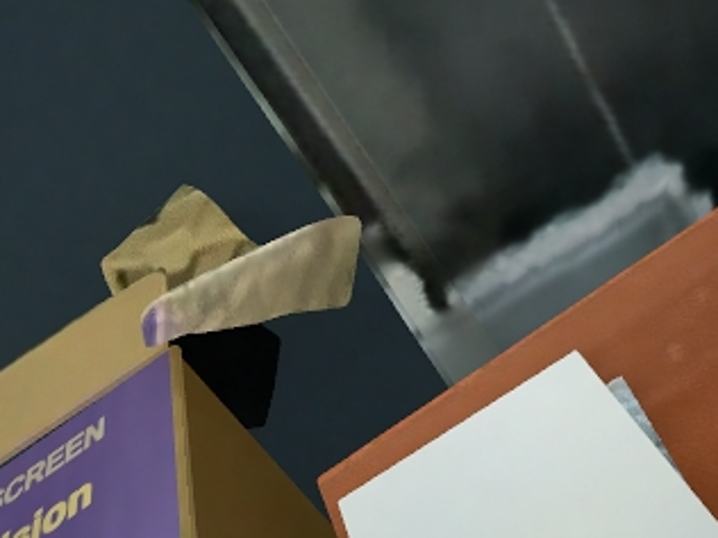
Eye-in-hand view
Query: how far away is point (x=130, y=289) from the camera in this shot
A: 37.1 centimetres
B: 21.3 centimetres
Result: A
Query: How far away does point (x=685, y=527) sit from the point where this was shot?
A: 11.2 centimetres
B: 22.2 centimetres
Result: B
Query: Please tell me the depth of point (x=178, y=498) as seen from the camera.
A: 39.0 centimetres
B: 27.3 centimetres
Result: B
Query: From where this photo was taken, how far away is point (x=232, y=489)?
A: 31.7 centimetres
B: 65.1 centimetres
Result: A
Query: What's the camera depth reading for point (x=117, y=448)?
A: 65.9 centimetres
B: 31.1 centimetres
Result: B
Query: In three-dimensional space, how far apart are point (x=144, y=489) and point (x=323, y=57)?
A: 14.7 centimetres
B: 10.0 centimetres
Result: A
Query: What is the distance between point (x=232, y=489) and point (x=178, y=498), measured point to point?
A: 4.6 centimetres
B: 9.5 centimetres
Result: A
